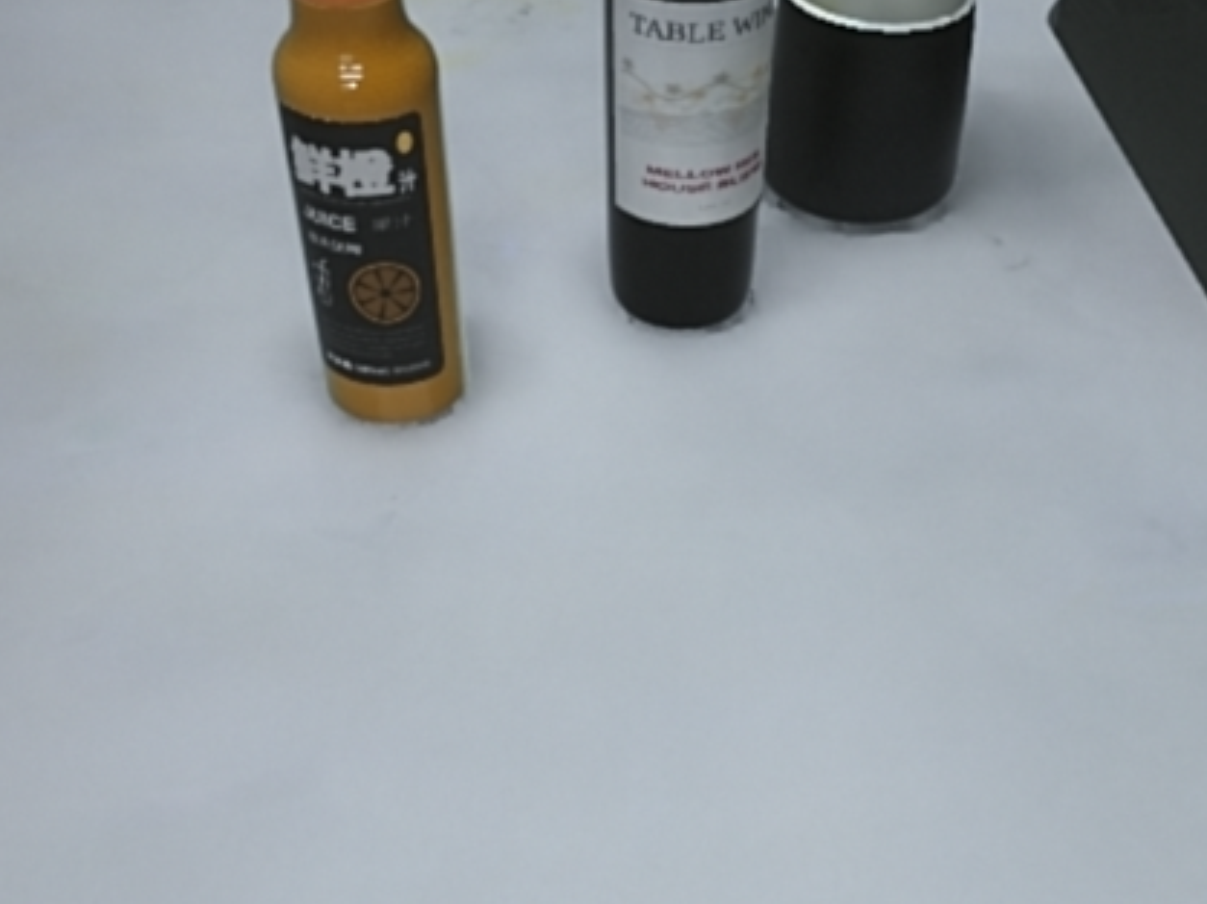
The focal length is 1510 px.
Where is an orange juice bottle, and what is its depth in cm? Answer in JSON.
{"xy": [376, 241], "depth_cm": 50.5}
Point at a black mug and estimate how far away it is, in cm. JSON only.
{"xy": [882, 88], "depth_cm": 62.1}
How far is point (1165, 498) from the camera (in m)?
0.558
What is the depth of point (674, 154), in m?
0.551
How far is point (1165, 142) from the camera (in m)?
2.227
